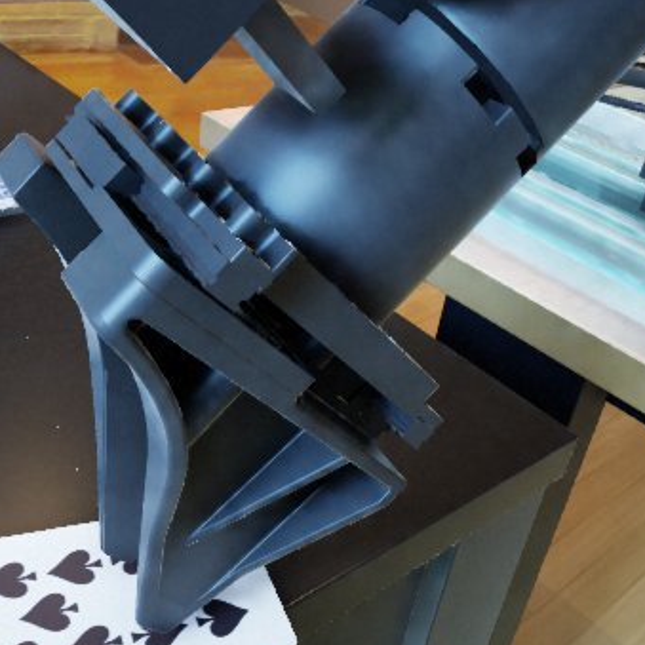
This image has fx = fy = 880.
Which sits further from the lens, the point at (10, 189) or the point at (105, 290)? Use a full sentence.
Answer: Of the two, the point at (105, 290) and the point at (10, 189), the farther is the point at (10, 189).
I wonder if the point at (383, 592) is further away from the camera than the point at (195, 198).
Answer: Yep.
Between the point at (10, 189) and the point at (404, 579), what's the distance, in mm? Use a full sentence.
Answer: A string stretched from the point at (10, 189) to the point at (404, 579) would measure 211 millimeters.
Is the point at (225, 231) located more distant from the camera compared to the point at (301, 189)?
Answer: Nope.
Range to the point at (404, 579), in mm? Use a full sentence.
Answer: The camera sees the point at (404, 579) at a depth of 333 millimeters.
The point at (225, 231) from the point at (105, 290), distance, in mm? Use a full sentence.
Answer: A string stretched from the point at (225, 231) to the point at (105, 290) would measure 23 millimeters.
